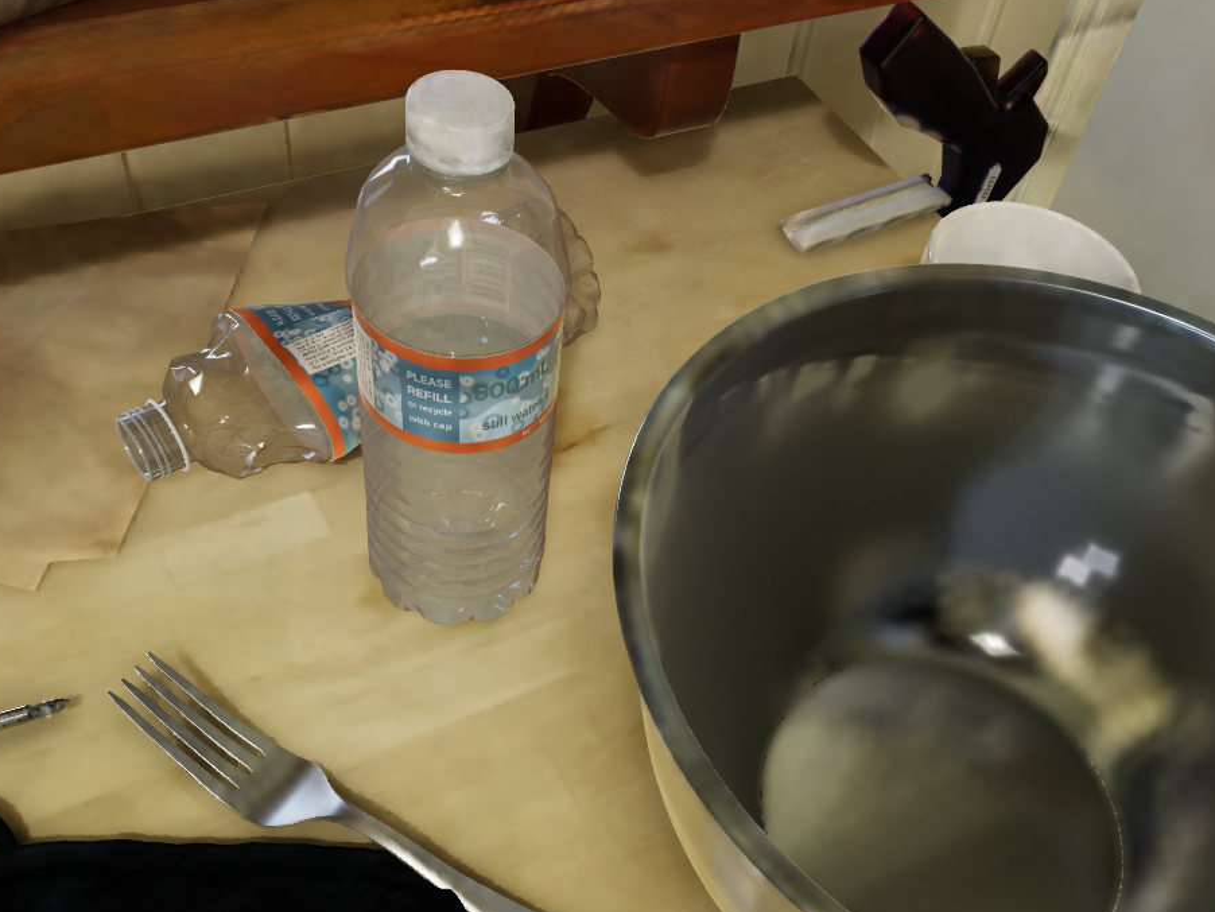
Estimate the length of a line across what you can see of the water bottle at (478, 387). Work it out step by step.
Physical size ≈ 6.0 cm
Edges: (358, 380), (557, 392)
Size in pixels = √((557 − 358)² + (392 − 380)²) = 199 px
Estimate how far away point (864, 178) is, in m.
0.675
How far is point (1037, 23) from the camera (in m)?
0.903
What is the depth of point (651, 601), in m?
0.385
